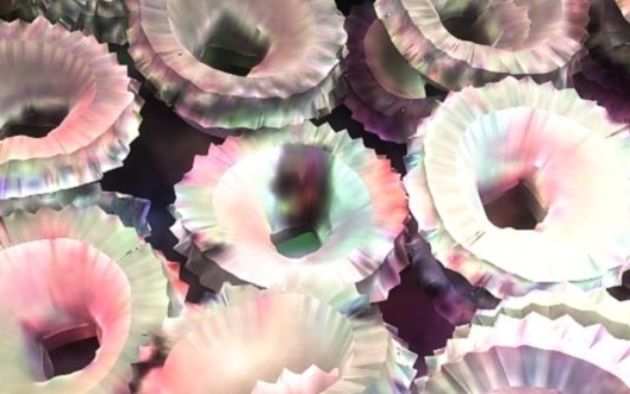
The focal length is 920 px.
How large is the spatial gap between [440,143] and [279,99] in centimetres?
5.1

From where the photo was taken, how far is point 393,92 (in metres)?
0.29

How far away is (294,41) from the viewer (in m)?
0.28

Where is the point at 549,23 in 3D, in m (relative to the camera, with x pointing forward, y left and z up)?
(0.274, -0.071, 0.053)

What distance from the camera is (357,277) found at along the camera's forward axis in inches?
9.32

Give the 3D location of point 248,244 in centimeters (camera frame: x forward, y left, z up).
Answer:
(24.8, 1.8, -1.3)

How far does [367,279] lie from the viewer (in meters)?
0.24

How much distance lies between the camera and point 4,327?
9.47 inches

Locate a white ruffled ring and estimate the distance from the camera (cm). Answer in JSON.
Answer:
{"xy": [316, 172], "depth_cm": 26.5}

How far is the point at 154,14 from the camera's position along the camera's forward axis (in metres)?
0.27

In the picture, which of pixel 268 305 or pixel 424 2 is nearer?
pixel 268 305

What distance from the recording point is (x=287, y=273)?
236 mm

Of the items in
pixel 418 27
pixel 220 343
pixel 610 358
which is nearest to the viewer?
pixel 610 358

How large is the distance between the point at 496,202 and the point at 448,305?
1.56 inches

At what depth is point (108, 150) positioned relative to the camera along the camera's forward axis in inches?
9.90

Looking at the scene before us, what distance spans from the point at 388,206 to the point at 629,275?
6.8cm

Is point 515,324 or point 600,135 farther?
point 600,135

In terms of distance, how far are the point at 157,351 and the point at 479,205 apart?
0.296 feet
